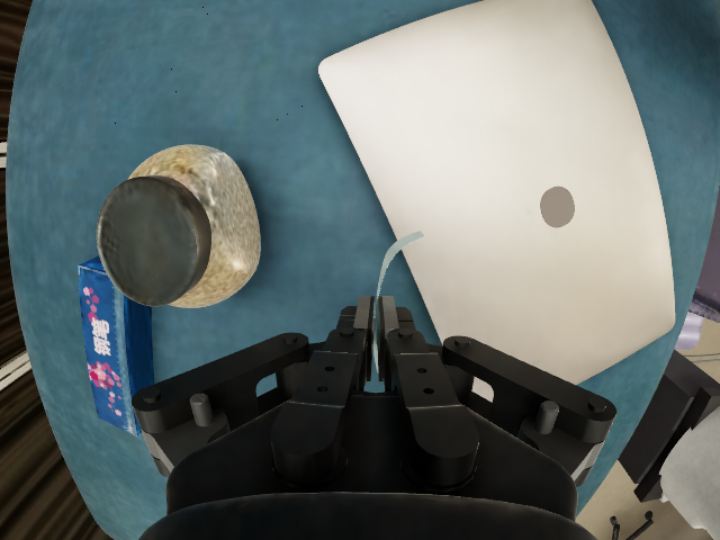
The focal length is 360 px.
The range from the camera to the clear jar at (230,240) is 18 centimeters.
The spot at pixel (69,515) is at a depth of 47 centimeters.
Checking the curved strip at (392,252) against the spot at pixel (673,345), the one with less depth is the curved strip at (392,252).
The spot at pixel (437,476) appears at a camera distance of 6 centimeters.
Of the spot at pixel (176,395) and the spot at pixel (21,208), the one with the larger depth is the spot at pixel (21,208).
